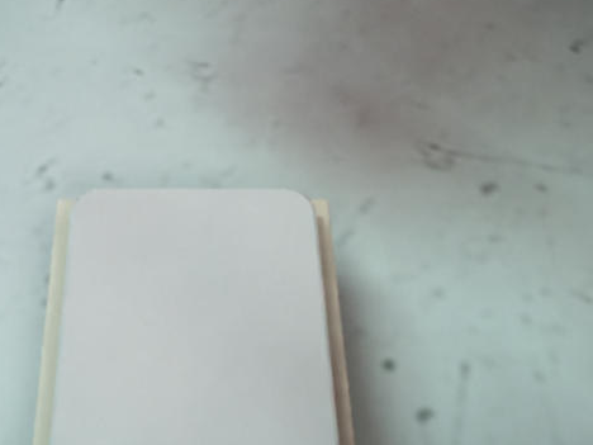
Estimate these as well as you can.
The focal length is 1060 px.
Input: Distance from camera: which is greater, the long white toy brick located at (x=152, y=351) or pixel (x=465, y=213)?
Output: pixel (x=465, y=213)
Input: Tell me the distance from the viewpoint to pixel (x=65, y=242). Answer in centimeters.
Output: 11.8 centimeters
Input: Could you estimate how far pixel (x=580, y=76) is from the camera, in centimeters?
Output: 17.1 centimeters
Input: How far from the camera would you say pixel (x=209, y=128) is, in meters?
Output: 0.157 meters
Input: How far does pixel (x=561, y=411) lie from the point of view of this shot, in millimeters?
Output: 132 millimeters
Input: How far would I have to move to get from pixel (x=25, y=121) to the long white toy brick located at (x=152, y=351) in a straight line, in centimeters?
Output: 6.3 centimeters
